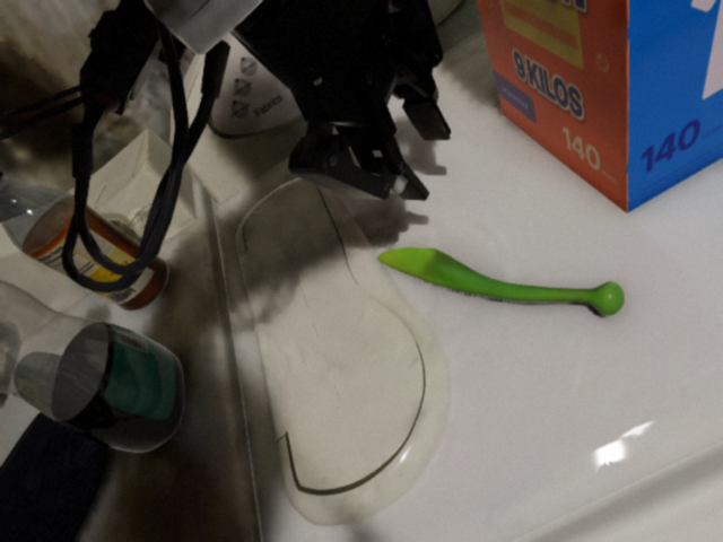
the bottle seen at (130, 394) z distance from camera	33.3 centimeters.
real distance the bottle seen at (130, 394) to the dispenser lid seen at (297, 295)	14.6 centimeters.
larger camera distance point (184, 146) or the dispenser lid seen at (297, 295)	The dispenser lid seen at (297, 295).
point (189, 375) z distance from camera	39.8 centimeters.
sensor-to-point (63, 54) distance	67.7 centimeters.
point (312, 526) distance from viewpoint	26.9 centimeters.
